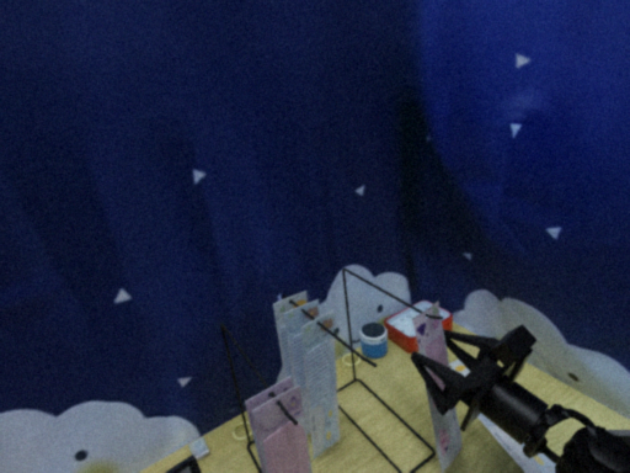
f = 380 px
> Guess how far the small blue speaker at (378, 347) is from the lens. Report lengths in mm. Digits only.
837
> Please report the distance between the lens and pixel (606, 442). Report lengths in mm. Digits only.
396
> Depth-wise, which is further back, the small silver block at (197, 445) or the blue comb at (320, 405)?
small silver block
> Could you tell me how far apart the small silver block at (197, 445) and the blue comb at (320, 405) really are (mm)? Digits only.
265
